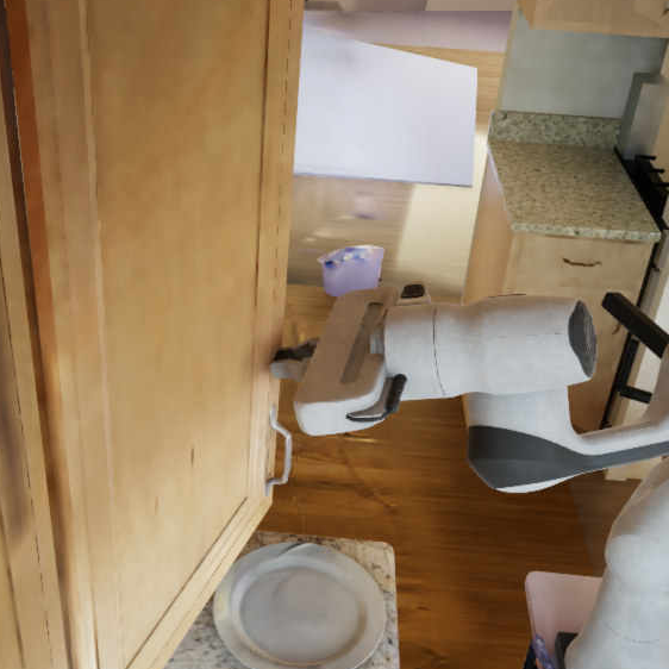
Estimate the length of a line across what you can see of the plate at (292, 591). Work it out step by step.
Real size ≈ 28.0 cm
Opposite edges: (213, 612), (385, 612)
Apparent size = 385 - 213 = 172 px
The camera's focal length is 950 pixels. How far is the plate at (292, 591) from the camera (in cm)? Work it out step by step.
Depth = focal length × real size / apparent size = 950 × 28.0 / 172 = 154.7 cm
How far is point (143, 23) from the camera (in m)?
0.575
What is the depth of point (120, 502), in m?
0.728
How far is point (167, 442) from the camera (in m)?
0.779
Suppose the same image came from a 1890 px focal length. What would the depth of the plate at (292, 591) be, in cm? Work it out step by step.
Depth = focal length × real size / apparent size = 1890 × 28.0 / 172 = 307.7 cm
